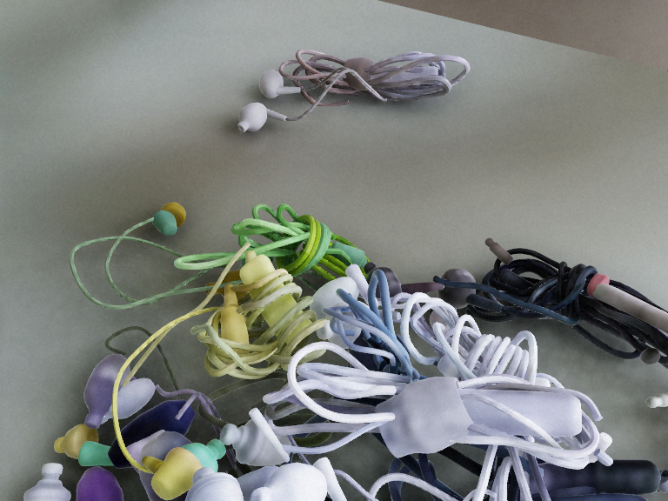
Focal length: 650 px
camera depth of the blue-grey earphones seen at x=370, y=344	17.5 cm
depth to the spot at pixel x=290, y=335	17.5 cm
the yellow earphones seen at x=164, y=482 observed depth	14.5 cm
the yellow earphones seen at x=164, y=482–the blue-grey earphones seen at x=370, y=344 distance	6.2 cm
the black earphones seen at x=584, y=301 ↔ the wound white earphones seen at x=449, y=324 distance	4.7 cm
the wound white earphones seen at x=449, y=324 z distance from camera	19.0 cm
